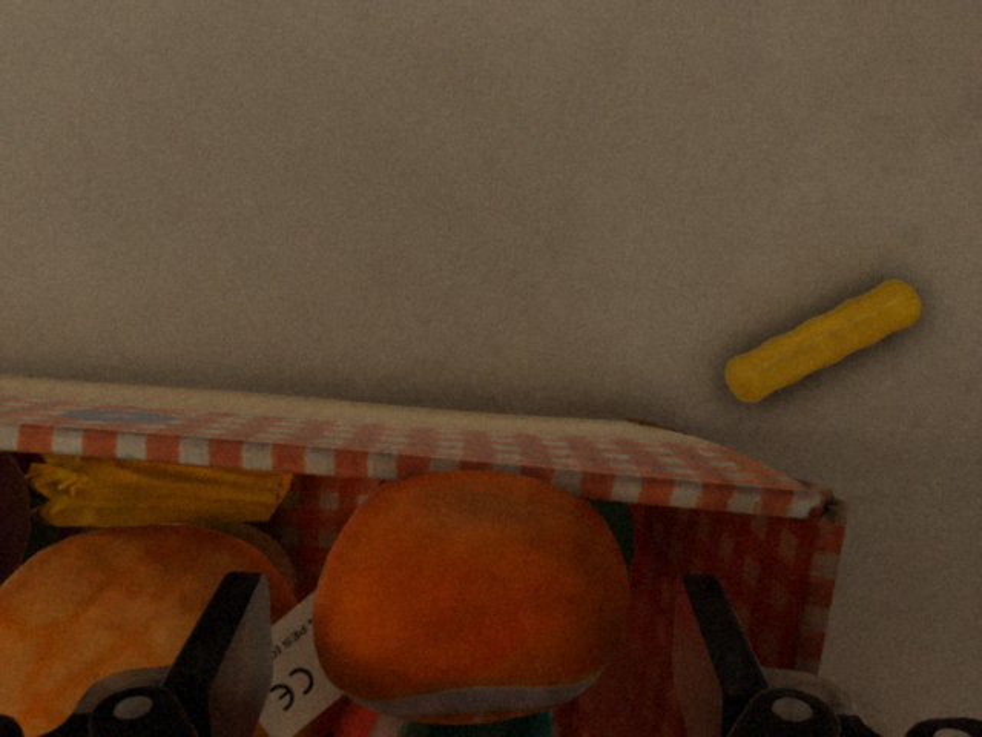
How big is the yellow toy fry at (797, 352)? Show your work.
True span ≈ 5.3 cm
Edges: (728, 388), (917, 293)
Apparent span = sqrt((917 - 728)^2 + (388 - 293)^2) = 212 px
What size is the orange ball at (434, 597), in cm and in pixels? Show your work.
True span ≈ 5.2 cm
Edges: (314, 597), (630, 597)
Apparent span = 630 - 314 = 316 px
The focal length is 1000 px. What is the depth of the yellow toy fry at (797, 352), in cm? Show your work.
Depth = focal length * true span / apparent span = 1000 * 5.3 / 212 = 25.0 cm
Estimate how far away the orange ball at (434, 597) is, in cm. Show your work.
Depth = focal length * true span / apparent span = 1000 * 5.2 / 316 = 16.5 cm
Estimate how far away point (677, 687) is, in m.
0.171
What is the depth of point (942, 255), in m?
0.265
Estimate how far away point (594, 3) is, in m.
0.248
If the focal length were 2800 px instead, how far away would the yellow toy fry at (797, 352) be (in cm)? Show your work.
Depth = focal length * true span / apparent span = 2800 * 5.3 / 212 = 70.0 cm
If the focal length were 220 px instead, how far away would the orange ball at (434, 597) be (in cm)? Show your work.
Depth = focal length * true span / apparent span = 220 * 5.2 / 316 = 3.6 cm
